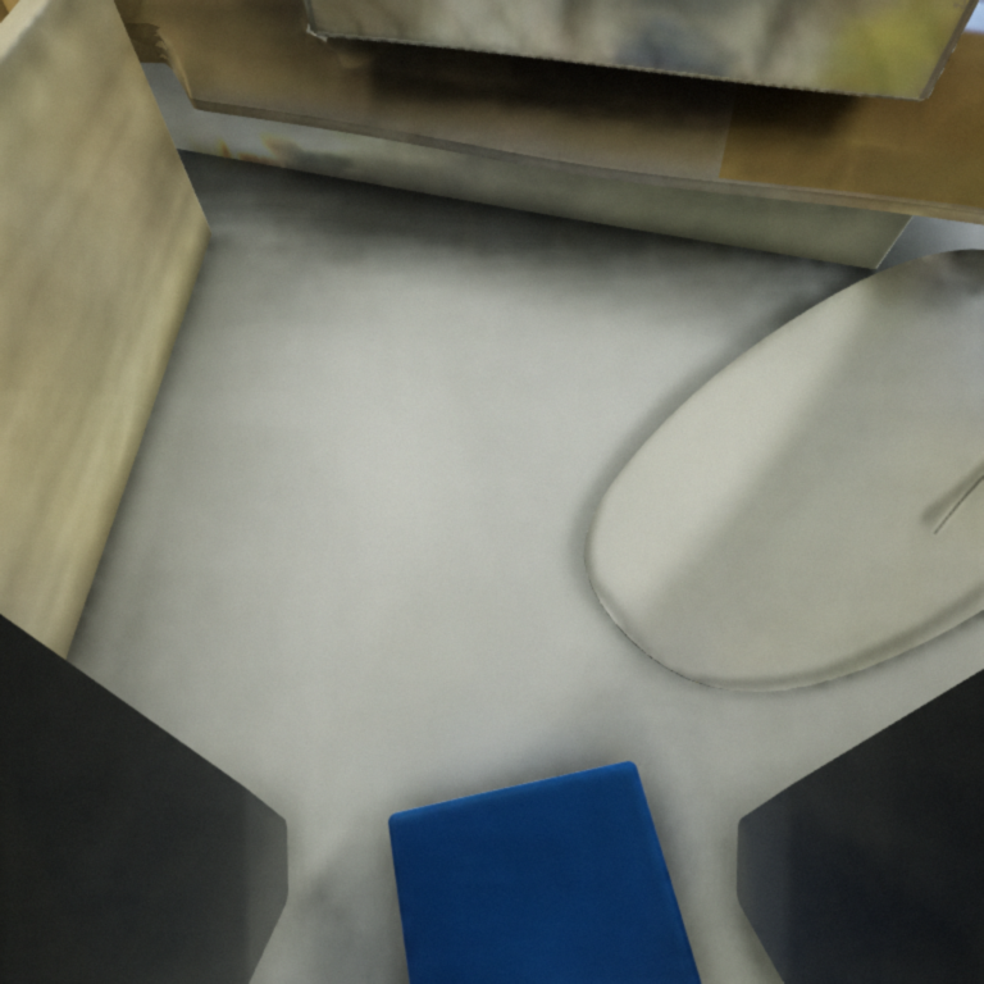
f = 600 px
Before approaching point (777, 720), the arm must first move 4.7 cm to the right and 1.0 cm up.
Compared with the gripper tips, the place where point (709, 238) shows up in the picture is higher.
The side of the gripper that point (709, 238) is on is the right.
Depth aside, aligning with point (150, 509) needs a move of 7.2 cm to the left and 4.6 cm up.
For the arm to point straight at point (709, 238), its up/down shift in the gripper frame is 11.7 cm up.
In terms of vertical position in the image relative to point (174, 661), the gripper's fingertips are further down.
